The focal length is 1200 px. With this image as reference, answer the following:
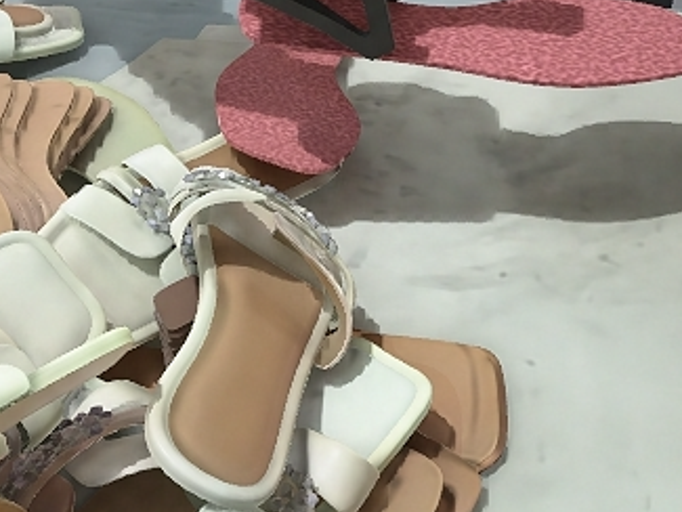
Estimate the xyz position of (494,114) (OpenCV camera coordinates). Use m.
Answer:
(0.095, -0.088, 0.747)

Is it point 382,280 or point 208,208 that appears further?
point 382,280

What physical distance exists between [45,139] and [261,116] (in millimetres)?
123

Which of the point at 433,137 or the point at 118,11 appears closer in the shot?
the point at 433,137

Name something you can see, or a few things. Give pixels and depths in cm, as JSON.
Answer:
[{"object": "pink insole", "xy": [456, 43], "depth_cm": 60.8}, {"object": "sandal", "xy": [280, 294], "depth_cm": 55.3}]

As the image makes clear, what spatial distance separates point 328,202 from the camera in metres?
0.69

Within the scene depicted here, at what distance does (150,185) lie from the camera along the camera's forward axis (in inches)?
24.32

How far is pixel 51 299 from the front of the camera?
1.719 ft

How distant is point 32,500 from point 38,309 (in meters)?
0.10

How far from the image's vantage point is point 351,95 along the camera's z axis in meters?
0.77

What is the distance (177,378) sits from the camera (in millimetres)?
466

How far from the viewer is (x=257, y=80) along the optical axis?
28.15 inches

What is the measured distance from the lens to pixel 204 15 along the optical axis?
848mm

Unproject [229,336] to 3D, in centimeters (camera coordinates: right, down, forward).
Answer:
(-4.7, 3.4, 50.6)

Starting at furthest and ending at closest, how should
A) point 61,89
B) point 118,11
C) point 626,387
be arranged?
point 118,11 → point 61,89 → point 626,387

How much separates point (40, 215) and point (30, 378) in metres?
0.21

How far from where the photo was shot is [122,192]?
1.940 ft
